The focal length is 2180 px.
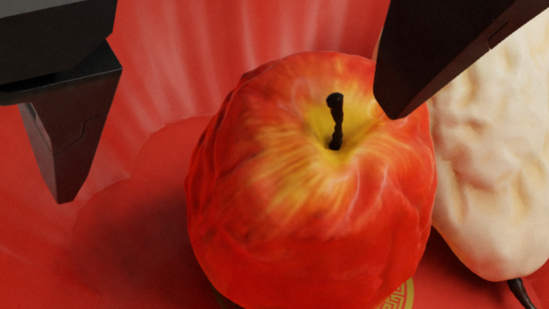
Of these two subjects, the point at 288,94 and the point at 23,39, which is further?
the point at 288,94

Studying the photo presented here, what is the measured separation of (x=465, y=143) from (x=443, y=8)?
105mm

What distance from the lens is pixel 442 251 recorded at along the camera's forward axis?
0.643 meters

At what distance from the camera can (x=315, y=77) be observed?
577 millimetres

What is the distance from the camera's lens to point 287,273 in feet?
1.877

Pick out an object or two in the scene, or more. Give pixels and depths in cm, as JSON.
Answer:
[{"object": "red apple", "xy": [287, 144], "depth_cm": 56.3}]

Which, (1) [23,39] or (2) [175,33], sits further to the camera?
(2) [175,33]

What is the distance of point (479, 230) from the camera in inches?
24.28

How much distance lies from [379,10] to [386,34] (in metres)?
0.154

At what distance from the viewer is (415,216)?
57.6 cm

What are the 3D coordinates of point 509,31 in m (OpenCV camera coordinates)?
(0.054, -0.029, 0.506)

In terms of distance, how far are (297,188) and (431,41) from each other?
6.4 centimetres

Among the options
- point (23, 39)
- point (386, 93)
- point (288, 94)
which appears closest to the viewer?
point (23, 39)

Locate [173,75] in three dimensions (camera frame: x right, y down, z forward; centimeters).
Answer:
(-3.1, -2.4, 66.5)

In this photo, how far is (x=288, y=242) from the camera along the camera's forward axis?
0.563 metres

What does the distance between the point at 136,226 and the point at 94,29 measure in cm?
21.1

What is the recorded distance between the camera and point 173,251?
24.59 inches

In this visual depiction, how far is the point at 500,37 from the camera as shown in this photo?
0.507 m
